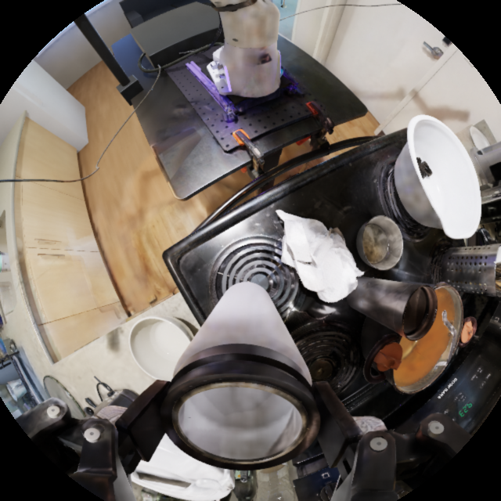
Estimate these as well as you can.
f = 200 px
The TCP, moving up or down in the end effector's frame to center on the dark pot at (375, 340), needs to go 9.8 cm down.
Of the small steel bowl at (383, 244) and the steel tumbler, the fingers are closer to the steel tumbler.
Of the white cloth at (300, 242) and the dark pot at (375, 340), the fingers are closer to the white cloth.
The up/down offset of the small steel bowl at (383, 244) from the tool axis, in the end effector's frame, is 9.0 cm up.
